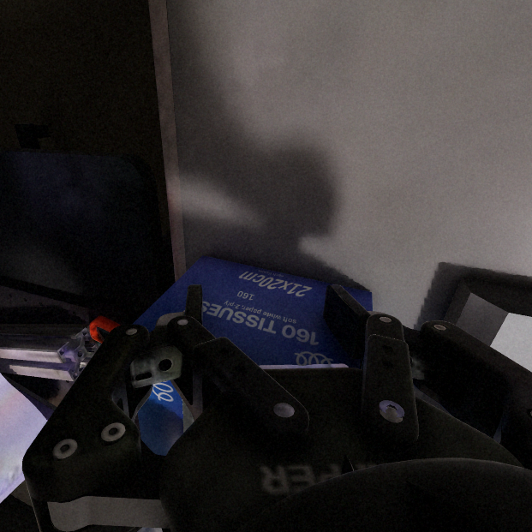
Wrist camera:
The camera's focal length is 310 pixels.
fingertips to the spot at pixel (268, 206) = 5.9cm.
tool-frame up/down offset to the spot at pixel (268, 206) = Up by 4.3cm.
